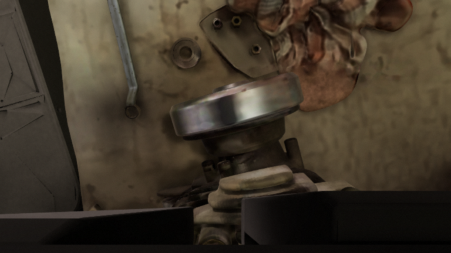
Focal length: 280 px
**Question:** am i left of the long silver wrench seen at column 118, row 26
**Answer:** nope

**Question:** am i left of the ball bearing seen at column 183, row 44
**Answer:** nope

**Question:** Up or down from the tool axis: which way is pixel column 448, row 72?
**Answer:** up

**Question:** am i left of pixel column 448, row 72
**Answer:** yep

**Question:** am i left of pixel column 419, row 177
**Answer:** yep

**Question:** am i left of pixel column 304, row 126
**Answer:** yep

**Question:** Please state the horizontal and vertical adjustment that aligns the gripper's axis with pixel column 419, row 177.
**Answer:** right 24.4 cm, down 5.6 cm

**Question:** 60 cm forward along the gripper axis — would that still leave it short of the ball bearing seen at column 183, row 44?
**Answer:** nope

